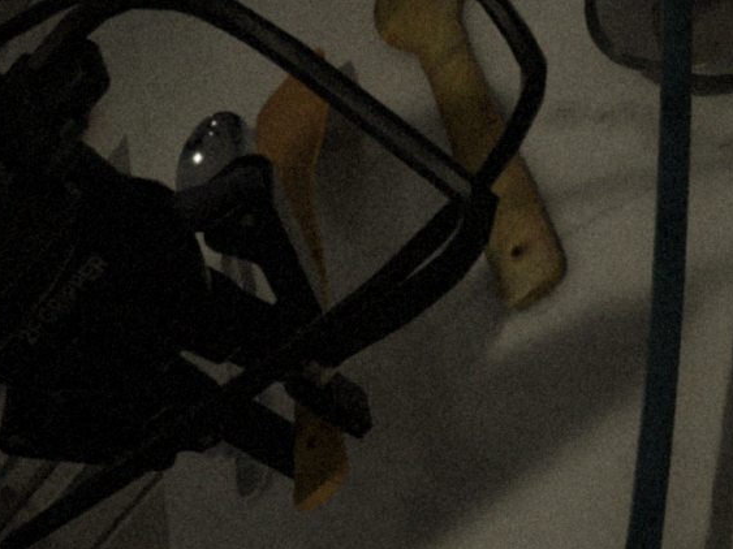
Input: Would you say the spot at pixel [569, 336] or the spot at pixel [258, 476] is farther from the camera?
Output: The spot at pixel [258, 476] is more distant.
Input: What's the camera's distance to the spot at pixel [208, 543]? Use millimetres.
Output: Looks like 474mm.
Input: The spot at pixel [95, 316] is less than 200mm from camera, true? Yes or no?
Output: No
